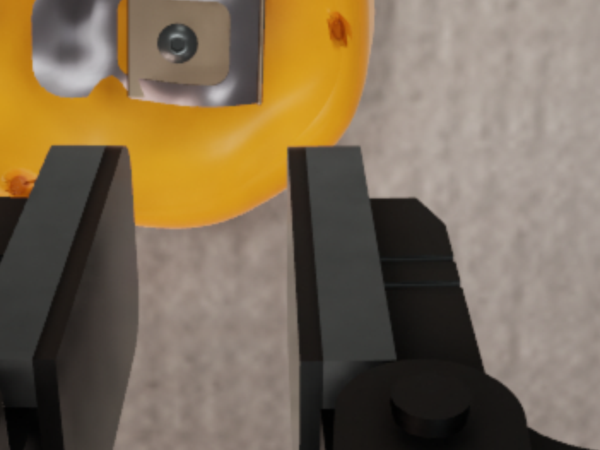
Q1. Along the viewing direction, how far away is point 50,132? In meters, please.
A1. Point 50,132 sits about 0.196 m away.

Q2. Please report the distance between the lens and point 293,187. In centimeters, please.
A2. Somewhere near 11.2 cm.

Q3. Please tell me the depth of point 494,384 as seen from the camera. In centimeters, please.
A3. 8.5 cm from the camera.

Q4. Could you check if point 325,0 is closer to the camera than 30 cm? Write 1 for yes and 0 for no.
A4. 1

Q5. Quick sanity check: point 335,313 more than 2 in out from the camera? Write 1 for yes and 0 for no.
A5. 1

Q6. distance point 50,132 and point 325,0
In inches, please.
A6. I get 1.8 in.

